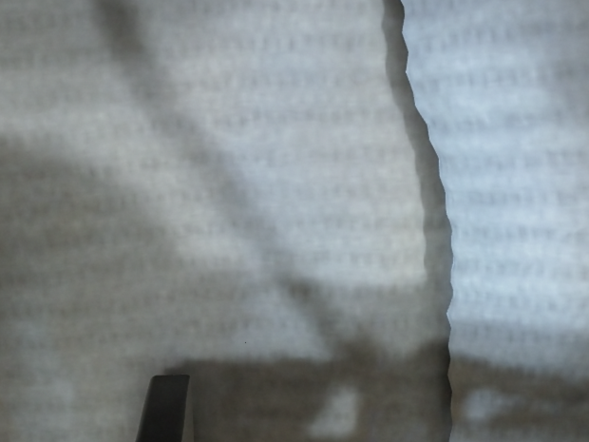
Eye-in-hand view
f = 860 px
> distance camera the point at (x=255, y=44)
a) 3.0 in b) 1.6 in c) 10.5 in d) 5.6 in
d
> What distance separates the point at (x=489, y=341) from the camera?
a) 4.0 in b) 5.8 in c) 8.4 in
b
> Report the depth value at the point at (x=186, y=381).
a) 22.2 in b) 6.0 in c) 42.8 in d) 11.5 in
b
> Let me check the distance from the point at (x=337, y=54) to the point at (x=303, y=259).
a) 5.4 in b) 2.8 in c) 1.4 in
c
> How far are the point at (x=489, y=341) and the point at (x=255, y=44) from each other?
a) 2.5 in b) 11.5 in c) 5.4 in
a
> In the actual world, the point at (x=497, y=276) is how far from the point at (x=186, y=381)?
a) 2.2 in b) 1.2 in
a
